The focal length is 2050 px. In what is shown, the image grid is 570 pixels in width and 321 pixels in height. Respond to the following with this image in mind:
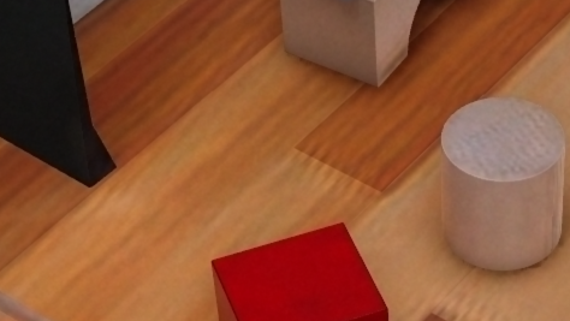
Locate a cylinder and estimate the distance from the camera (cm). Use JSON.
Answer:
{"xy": [508, 164], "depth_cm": 46.5}

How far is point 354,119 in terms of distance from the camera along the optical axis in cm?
52.5

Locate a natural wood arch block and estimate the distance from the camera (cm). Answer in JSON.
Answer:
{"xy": [370, 30], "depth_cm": 51.9}

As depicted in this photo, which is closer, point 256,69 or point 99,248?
point 99,248

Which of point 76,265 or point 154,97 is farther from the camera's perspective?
point 154,97

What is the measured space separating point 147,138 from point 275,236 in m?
0.049

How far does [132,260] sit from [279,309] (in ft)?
0.213

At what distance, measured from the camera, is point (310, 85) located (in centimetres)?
53.5

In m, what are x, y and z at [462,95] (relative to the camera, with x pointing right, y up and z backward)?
(0.046, 0.017, -0.529)

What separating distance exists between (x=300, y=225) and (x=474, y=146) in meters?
0.052

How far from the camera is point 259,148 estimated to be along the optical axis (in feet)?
1.703

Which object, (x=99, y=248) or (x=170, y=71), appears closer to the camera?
(x=99, y=248)

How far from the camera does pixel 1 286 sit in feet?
1.608

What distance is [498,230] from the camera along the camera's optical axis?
0.473m

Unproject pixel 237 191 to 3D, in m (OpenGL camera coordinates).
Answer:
(-0.012, -0.008, -0.508)

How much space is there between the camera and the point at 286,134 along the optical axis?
52.2 centimetres

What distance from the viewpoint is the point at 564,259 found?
0.485m

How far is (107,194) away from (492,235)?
9.9cm

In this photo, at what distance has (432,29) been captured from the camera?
1.799 ft

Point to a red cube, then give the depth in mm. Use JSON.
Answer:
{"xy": [286, 299], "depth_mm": 442}
